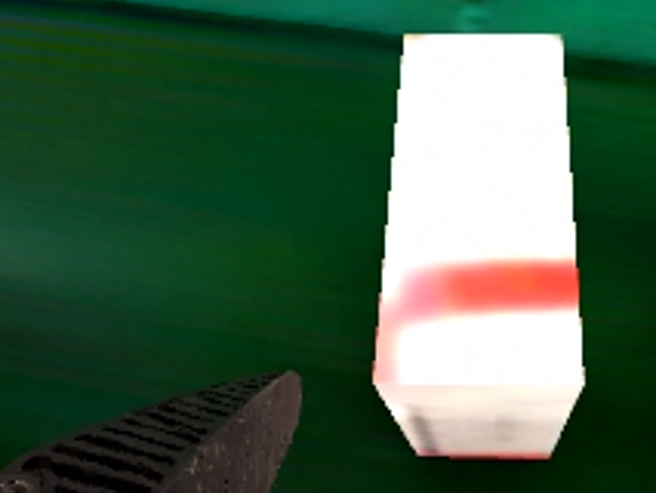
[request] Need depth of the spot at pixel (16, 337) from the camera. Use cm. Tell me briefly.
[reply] About 38.6 cm from the camera.
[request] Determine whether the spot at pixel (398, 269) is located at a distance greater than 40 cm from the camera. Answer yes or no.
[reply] no
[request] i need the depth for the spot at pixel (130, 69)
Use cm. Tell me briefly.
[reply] I'd estimate 45.9 cm.
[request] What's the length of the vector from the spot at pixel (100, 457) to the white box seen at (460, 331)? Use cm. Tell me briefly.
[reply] Estimated: 11.0 cm.
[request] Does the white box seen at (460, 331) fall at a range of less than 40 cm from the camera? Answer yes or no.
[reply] yes
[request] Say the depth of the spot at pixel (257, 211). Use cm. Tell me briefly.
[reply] 38.9 cm or so.
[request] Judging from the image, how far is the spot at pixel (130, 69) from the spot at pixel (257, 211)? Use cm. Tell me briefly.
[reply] Straight line: 14.5 cm.
